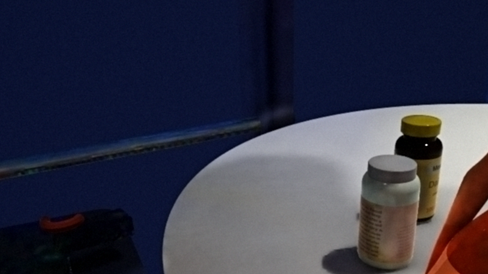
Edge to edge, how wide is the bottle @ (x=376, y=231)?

0.050 meters

